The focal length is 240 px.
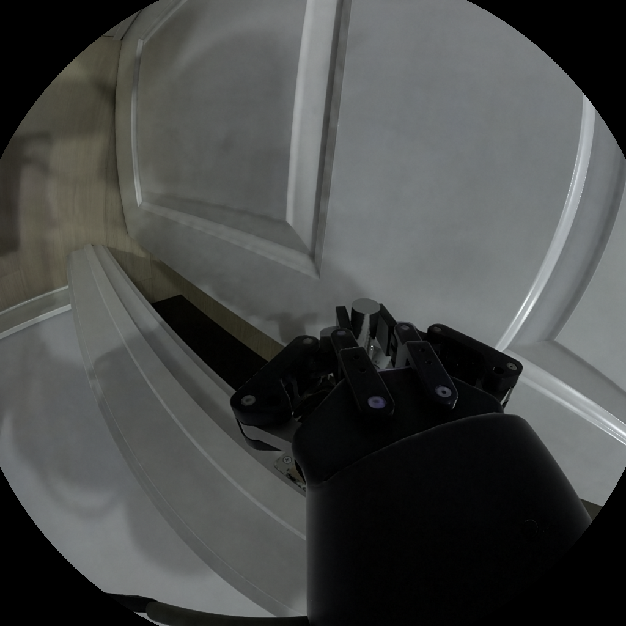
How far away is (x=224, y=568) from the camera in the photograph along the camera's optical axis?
9.9 cm

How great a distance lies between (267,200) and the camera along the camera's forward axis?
234 millimetres

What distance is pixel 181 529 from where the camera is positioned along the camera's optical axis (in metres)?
0.12

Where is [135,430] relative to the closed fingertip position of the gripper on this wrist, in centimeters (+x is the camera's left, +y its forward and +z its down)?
(21.4, 0.4, 11.6)

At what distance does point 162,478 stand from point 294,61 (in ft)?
1.29

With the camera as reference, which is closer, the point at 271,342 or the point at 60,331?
the point at 60,331

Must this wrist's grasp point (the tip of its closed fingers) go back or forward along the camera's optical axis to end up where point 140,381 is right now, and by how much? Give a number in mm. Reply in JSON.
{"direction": "forward", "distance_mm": 58}

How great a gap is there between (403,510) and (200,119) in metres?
0.39

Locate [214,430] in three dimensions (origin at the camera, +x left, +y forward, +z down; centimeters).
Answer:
(9.4, 19.9, 11.3)

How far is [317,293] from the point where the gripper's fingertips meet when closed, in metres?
0.09

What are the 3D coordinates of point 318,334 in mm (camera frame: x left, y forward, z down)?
(-6, 280, 25)

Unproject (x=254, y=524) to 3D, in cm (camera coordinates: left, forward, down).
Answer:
(4.8, 13.8, 17.2)

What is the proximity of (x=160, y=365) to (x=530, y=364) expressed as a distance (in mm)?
391

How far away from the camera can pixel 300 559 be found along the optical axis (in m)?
0.12

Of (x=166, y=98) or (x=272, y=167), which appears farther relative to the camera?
(x=166, y=98)

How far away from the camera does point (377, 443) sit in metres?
0.07

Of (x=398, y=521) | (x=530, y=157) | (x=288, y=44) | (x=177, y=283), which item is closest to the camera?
(x=398, y=521)

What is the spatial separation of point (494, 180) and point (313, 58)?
181 mm

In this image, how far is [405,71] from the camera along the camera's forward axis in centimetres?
9.7

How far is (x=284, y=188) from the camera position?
0.21 meters

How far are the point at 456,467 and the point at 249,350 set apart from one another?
0.78 metres

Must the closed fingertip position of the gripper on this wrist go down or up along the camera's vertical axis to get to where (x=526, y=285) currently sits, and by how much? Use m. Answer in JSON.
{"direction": "up", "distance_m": 0.023}

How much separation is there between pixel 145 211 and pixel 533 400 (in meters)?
0.77

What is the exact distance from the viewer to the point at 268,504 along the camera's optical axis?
149mm

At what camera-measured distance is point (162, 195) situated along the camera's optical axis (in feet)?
1.24

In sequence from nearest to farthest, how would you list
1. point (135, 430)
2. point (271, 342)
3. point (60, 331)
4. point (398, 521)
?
point (398, 521), point (135, 430), point (60, 331), point (271, 342)

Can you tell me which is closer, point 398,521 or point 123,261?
point 398,521
